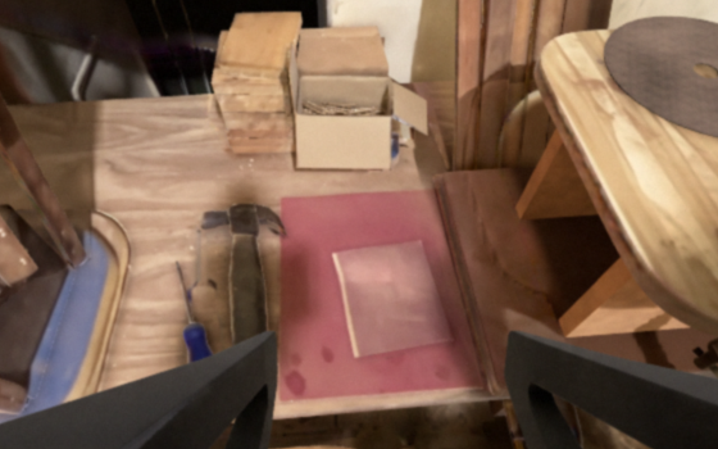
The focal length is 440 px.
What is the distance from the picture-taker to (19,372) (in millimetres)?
420

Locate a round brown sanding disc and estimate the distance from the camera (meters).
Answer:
(653, 54), 0.431 meters

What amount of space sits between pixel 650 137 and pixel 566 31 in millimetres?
259

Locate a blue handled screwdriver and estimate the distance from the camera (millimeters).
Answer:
(199,352), 471 millimeters

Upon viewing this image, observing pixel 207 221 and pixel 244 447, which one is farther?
pixel 207 221

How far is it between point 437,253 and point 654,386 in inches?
20.19

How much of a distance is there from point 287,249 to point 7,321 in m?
0.296

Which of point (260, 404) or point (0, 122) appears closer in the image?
point (260, 404)

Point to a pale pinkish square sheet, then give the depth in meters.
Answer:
(378, 277), 0.549 meters

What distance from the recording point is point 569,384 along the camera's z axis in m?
0.087

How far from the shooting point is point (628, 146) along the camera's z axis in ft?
1.200

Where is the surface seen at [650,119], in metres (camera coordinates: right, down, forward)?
(0.248, -0.089, 0.384)

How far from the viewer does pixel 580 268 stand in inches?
20.99

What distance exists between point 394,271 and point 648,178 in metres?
0.289

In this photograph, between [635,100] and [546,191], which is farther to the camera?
[546,191]

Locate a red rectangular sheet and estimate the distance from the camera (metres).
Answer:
(305,370), 0.485 metres

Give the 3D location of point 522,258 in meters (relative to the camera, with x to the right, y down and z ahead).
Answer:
(0.196, 0.041, 0.539)

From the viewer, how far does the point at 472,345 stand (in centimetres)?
50.7

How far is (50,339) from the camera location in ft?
1.543

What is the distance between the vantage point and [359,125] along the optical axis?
1.943ft

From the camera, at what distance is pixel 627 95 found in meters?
0.401

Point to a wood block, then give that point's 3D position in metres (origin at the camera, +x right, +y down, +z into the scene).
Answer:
[253,37], at (-0.147, -0.259, 0.604)
